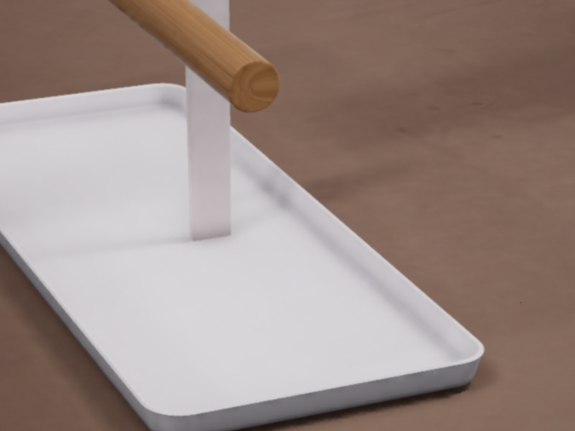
| viewer distance to the white towel rack at [152, 243] (inches) | 29 |
| the point at [119, 263] depth (from camera) (inches) | 29 |
| the point at [503, 336] depth (inches) | 27 |
| distance camera to the point at [132, 229] (inches) | 30 |
| the point at [55, 221] z-depth (inches) | 30 |
| the point at [37, 381] z distance from camera (inches) | 26 |
| depth of the point at [78, 372] (inches) | 26 |
| the point at [78, 372] distance from the white towel rack at [152, 243] (inches) | 3 |
